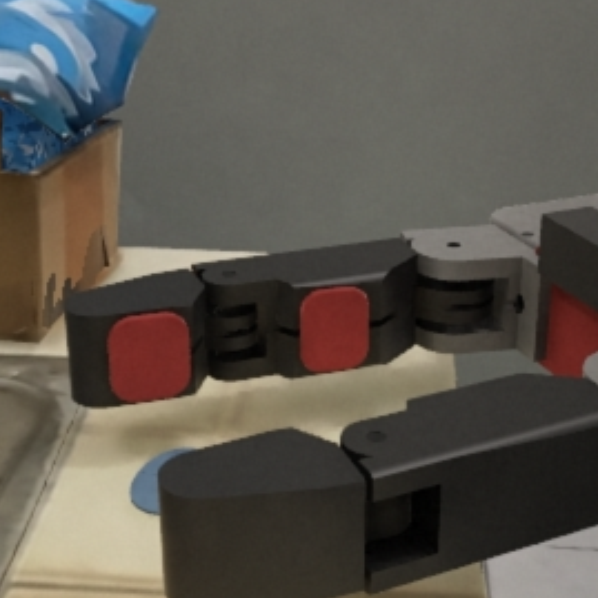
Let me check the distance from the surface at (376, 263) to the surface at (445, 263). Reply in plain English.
It's about 1.1 inches.
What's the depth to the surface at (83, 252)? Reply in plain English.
23.4 inches.
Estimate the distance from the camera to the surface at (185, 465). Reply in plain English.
That's 13.4 inches.
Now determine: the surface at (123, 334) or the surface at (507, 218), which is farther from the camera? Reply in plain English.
My answer is the surface at (507, 218).
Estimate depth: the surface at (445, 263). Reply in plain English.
18.8 inches or so.
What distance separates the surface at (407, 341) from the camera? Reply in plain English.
About 19.4 inches from the camera.
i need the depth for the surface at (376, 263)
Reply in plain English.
18.7 inches.
